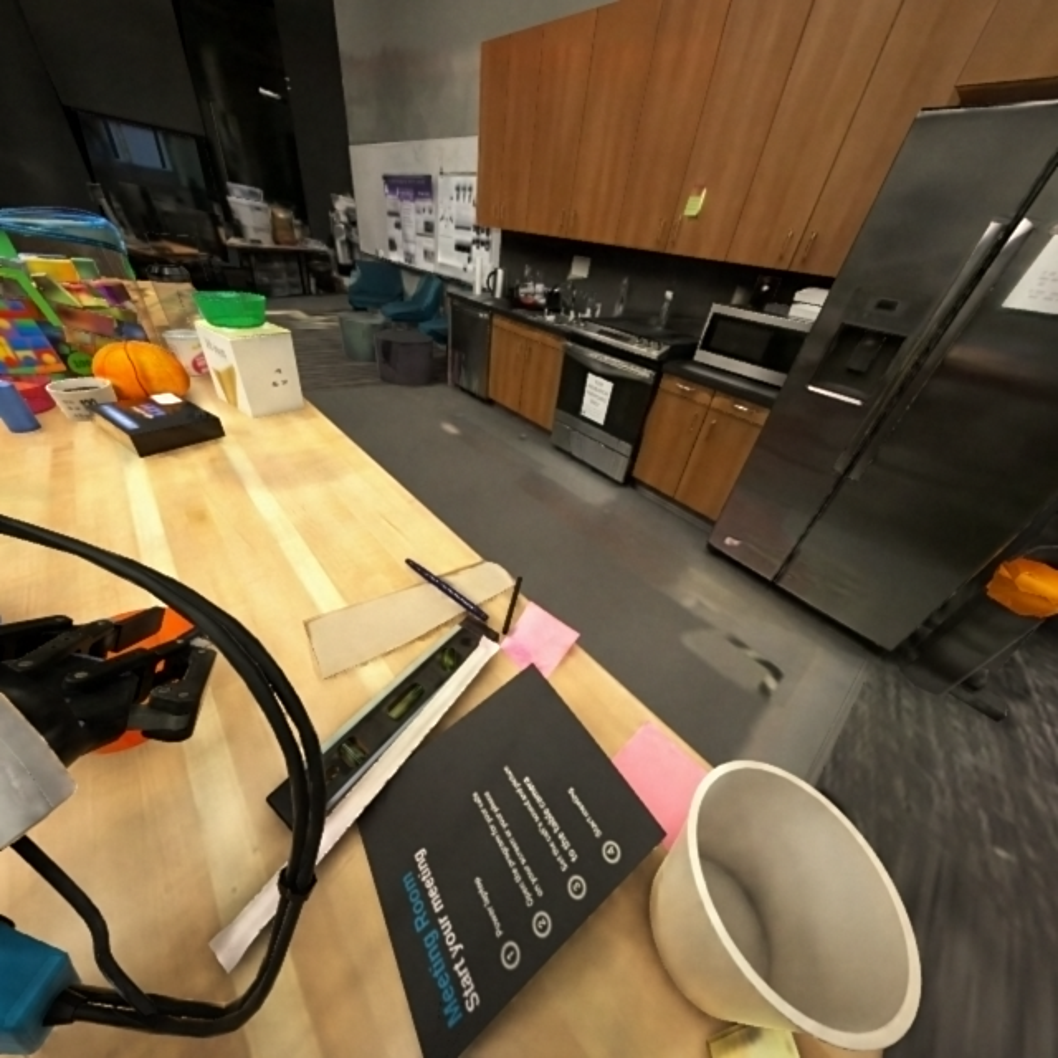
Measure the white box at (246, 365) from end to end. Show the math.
Physical size ≈ 18.6 cm
Edge pixels: (210, 372), (294, 357)
Apparent size = √((294 - 210)² + (372 - 357)²) = 85 px
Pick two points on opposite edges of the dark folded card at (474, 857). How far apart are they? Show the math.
Physical size ≈ 15.4 cm
Edge pixels: (390, 777), (564, 942)
Apparent size = √((564 - 390)² + (942 - 777)²) = 240 px
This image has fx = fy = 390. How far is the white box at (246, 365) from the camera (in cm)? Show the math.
Depth = focal length × physical size / apparent size = 390 × 18.6 / 85 = 85.3 cm
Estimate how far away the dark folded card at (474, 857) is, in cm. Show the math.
Depth = focal length × physical size / apparent size = 390 × 15.4 / 240 = 25.0 cm
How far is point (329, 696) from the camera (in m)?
0.36
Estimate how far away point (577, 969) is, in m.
0.24
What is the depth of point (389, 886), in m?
0.26
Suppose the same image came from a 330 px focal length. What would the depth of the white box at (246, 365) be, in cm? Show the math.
Depth = focal length × physical size / apparent size = 330 × 18.6 / 85 = 72.2 cm
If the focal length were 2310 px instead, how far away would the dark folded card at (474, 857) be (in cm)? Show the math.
Depth = focal length × physical size / apparent size = 2310 × 15.4 / 240 = 148.2 cm
